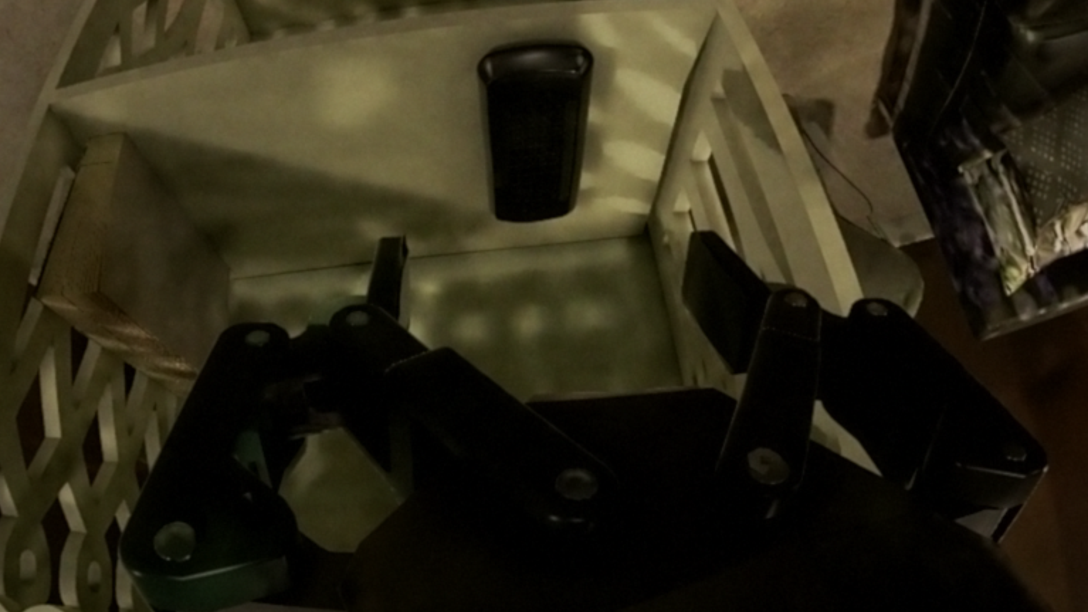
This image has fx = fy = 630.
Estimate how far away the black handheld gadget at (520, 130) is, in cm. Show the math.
Actual size: about 6.0 cm
Opposite edges: (480, 130), (587, 130)
Size in the image = 587 - 480 = 107 px
Depth = focal length * actual size / size in the image = 630 * 6.0 / 107 = 35.3 cm
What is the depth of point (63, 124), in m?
0.318
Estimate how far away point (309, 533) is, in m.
0.392
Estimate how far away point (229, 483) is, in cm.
7.4
